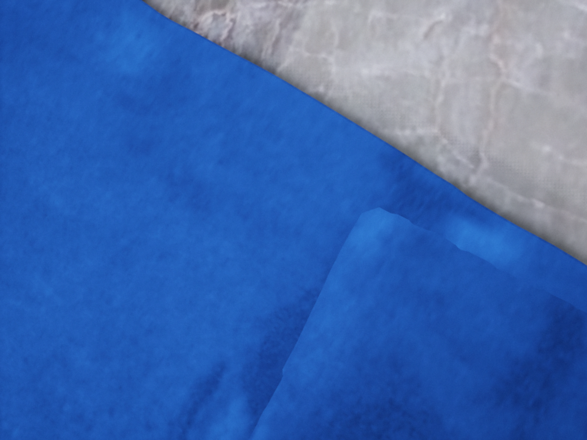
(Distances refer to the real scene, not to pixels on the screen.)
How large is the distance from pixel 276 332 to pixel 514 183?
0.194 feet

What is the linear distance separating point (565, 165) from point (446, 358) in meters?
0.047

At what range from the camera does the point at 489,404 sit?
0.125 meters

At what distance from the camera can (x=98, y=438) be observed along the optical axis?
14.6 centimetres

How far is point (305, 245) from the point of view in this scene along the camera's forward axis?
0.140 meters

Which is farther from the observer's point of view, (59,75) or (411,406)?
(59,75)

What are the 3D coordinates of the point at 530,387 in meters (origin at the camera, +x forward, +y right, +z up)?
(0.124, 0.045, -0.032)

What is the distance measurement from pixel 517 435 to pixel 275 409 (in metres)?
0.048

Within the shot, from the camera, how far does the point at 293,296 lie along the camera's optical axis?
0.139m

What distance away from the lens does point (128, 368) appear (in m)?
0.147

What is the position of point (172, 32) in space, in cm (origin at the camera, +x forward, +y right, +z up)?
(15.5, -2.9, 4.5)

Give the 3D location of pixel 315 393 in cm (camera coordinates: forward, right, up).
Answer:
(13.4, 0.5, -3.6)

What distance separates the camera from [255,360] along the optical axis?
0.139m

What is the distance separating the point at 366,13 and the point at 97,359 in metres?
0.101

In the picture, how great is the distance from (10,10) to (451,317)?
0.134 meters

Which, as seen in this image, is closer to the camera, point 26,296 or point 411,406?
point 411,406

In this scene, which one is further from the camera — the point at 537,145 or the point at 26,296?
the point at 26,296

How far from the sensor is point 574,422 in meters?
0.121

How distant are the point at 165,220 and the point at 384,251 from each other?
0.051m

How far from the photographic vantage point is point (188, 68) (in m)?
0.153

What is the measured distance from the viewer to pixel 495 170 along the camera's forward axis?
138mm
